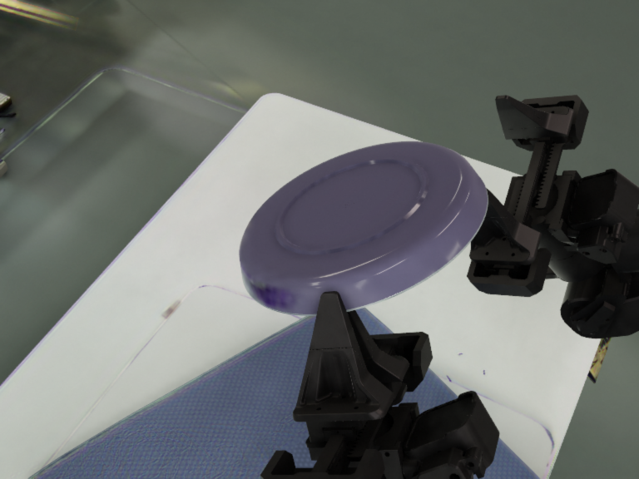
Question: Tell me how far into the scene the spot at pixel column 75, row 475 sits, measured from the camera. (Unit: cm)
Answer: 89.2 cm

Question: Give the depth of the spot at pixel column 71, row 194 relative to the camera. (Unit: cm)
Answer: 237.4 cm

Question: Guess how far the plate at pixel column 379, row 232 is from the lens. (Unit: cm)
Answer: 56.3 cm

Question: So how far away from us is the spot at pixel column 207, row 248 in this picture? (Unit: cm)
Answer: 117.4 cm

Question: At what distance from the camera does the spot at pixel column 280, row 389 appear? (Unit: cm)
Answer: 96.4 cm

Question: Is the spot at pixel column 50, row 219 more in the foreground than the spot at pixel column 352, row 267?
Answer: no

